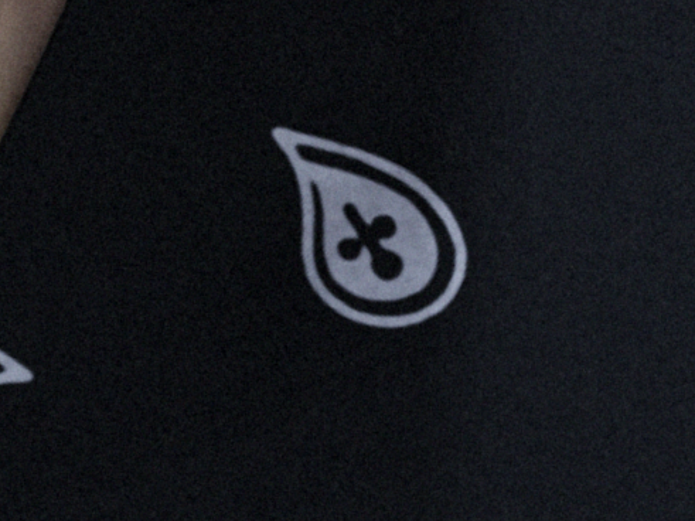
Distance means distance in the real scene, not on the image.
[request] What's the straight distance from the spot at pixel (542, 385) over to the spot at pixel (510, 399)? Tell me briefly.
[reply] ~3 millimetres
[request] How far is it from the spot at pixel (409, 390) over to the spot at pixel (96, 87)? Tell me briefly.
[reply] ~42 millimetres
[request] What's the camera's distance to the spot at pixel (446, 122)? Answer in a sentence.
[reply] It's 147 millimetres away.
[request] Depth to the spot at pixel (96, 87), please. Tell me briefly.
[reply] Maybe 142 millimetres.
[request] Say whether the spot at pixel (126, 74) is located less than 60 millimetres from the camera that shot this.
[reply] No.
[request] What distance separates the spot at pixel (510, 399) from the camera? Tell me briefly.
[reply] Depth: 151 millimetres.
